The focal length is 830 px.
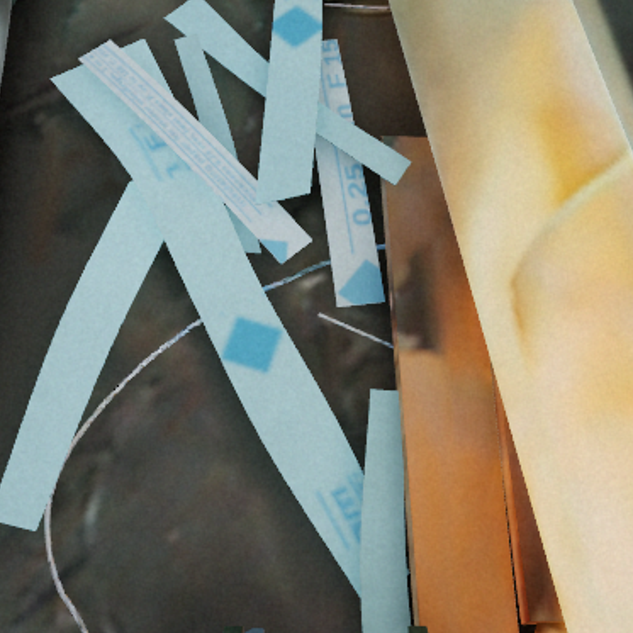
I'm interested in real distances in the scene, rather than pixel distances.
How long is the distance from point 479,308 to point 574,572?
62mm

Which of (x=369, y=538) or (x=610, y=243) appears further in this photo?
(x=369, y=538)

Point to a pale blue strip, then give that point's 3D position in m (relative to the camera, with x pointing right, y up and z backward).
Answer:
(126, 246), at (-0.053, 0.019, -0.230)

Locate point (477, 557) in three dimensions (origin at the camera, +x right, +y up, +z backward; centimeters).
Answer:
(3.7, -5.5, -18.7)

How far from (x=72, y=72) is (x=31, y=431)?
11.5 cm

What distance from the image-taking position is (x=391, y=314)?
0.22 meters

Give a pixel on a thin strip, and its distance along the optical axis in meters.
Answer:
(226,36), 0.262 meters

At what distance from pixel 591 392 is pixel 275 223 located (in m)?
0.11

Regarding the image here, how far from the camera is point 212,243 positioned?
0.747ft

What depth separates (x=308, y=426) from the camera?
0.21 m

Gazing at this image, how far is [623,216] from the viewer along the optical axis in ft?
0.56

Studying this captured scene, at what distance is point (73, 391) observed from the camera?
211 mm

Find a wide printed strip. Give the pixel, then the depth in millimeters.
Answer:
[185,202], 234 millimeters

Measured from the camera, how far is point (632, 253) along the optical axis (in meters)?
0.17

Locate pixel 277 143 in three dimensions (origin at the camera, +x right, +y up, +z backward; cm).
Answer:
(-1.1, 4.9, -23.9)

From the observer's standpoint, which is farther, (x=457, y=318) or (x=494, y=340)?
(x=457, y=318)

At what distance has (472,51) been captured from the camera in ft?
0.64

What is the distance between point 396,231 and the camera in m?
0.22

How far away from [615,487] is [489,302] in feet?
0.16

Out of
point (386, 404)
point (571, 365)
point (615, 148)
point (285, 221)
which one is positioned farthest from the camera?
point (285, 221)
